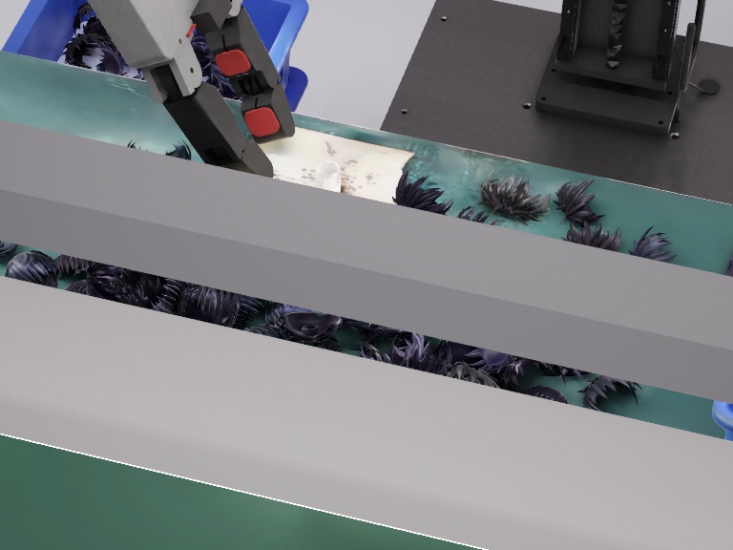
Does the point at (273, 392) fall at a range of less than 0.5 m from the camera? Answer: no
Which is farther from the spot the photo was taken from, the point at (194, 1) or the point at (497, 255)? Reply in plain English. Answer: Comparing the point at (497, 255) and the point at (194, 1), the more distant object is the point at (194, 1).
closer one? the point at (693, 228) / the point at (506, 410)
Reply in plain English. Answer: Of the two, the point at (693, 228) and the point at (506, 410), the one nearest the camera is the point at (506, 410).
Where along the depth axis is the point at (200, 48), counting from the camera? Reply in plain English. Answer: The point at (200, 48) is at a depth of 2.87 m.
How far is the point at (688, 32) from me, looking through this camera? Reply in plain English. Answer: The photo places the point at (688, 32) at a depth of 2.99 m.
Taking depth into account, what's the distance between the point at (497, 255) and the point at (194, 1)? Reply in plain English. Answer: Taking depth into account, the point at (497, 255) and the point at (194, 1) are 1.52 m apart.
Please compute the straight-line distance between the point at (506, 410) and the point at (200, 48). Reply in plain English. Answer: Measured in 3D, the distance from the point at (506, 410) to the point at (200, 48) is 1.97 m.
